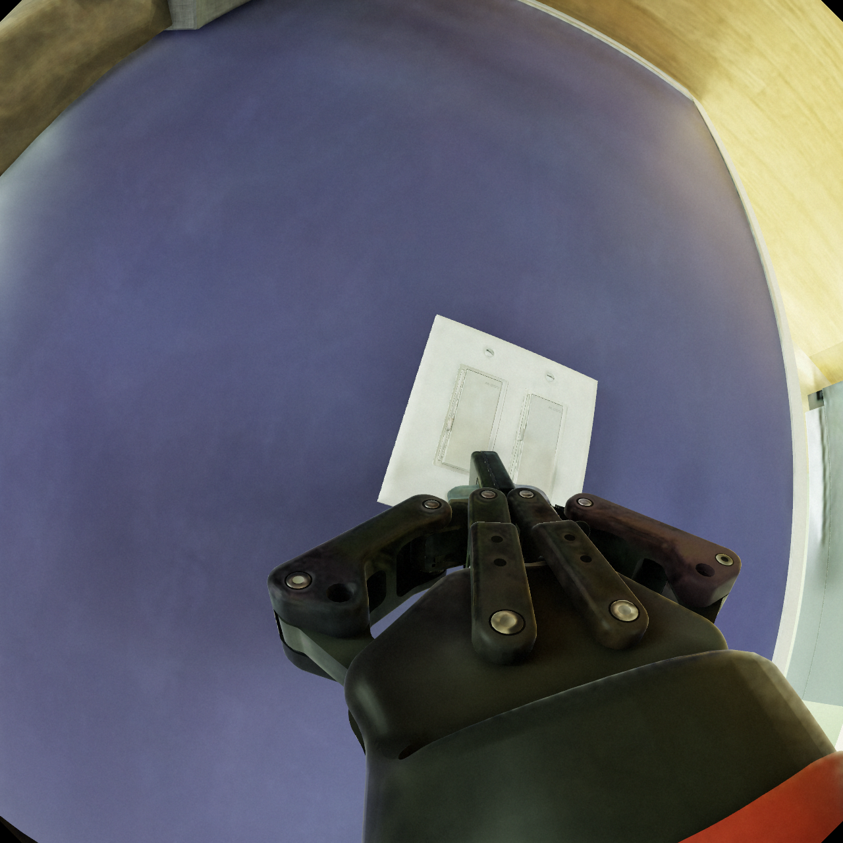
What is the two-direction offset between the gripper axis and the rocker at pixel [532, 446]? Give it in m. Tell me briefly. You'd move 0.045 m to the right and 0.019 m down.
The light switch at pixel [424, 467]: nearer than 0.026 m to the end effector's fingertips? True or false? False.
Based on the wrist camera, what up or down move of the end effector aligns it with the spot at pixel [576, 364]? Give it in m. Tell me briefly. About 0.025 m up.
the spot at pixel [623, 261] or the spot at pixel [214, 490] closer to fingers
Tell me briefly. the spot at pixel [214, 490]
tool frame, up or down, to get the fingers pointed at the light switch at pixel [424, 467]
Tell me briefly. It's down.
